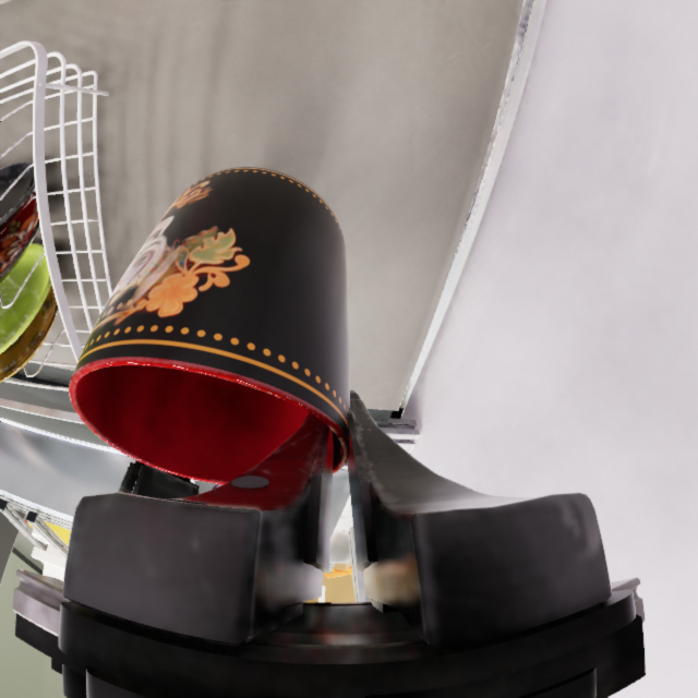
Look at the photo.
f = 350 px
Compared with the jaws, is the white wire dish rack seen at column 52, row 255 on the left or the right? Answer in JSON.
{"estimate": "left"}
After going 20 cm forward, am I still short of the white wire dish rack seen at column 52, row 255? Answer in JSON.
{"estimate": false}
